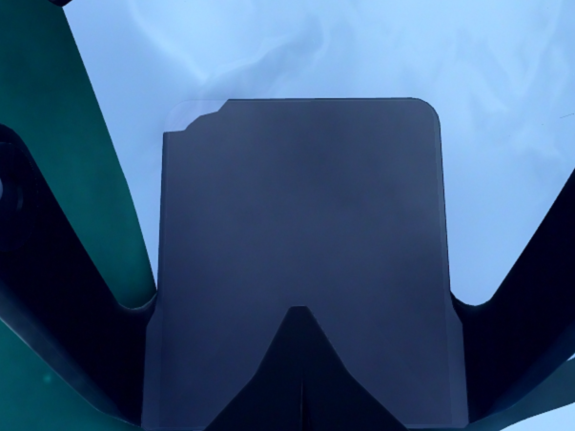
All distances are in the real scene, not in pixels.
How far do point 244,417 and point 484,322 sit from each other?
174 mm

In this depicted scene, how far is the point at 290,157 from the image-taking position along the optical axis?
0.23 meters

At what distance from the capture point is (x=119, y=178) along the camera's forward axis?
0.24 metres

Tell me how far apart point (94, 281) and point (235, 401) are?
13.2cm

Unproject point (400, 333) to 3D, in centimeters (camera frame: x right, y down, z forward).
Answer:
(4.8, 5.0, 21.5)

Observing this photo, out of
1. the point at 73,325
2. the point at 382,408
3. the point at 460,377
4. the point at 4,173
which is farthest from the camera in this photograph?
the point at 460,377

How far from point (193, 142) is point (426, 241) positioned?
0.11 m

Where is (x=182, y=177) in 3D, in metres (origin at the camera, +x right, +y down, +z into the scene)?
(-0.047, -0.017, 0.228)

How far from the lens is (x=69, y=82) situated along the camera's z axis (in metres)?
0.25

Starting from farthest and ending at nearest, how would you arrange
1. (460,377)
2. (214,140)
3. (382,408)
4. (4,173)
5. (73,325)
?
(214,140) → (460,377) → (73,325) → (4,173) → (382,408)

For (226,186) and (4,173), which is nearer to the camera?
(4,173)

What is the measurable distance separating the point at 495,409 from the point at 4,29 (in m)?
0.28

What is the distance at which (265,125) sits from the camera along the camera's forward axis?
0.23 metres

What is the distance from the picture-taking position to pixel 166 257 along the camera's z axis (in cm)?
22.2

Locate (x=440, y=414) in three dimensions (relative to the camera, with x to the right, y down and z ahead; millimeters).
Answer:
(63, 82, 209)

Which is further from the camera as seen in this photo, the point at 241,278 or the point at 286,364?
the point at 241,278

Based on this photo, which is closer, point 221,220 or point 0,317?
point 0,317

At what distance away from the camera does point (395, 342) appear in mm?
214

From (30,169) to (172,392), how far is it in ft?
0.38

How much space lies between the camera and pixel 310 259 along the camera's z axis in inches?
8.69

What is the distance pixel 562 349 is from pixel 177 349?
145 millimetres

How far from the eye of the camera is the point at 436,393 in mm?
210

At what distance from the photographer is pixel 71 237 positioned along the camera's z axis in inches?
6.52
